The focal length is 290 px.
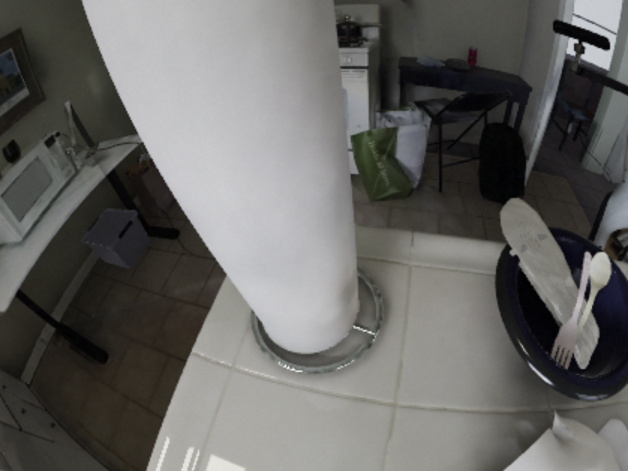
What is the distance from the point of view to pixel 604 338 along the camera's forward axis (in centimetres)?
17.9

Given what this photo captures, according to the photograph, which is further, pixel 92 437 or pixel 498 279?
pixel 92 437

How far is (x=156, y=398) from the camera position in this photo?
42.11 inches

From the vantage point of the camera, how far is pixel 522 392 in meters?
0.184

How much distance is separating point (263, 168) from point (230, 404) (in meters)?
0.222

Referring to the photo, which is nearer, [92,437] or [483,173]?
[92,437]

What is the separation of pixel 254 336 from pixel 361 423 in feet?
0.423

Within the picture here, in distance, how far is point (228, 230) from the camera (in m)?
0.123

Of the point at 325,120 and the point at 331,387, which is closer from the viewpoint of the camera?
the point at 325,120

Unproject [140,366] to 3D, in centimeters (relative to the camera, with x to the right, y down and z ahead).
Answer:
(-91.2, 65.6, 118.8)

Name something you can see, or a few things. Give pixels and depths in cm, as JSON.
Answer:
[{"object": "metal paper towel holder", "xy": [378, 315], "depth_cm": 25.8}, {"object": "white paper towel roll", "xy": [269, 63], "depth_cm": 7.6}, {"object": "white microwave", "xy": [29, 182], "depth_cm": 90.7}, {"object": "green shopping bag", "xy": [388, 144], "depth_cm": 156.1}, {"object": "backpack", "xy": [502, 188], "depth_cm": 158.6}]

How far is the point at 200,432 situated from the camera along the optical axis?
20.4cm

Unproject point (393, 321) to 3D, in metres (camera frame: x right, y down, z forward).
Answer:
(0.076, 0.083, 0.259)

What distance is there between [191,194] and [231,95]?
48 mm

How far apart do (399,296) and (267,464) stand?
204 mm

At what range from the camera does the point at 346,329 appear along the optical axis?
241 millimetres

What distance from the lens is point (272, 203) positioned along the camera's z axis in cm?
11.3

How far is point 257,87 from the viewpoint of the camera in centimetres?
8.0
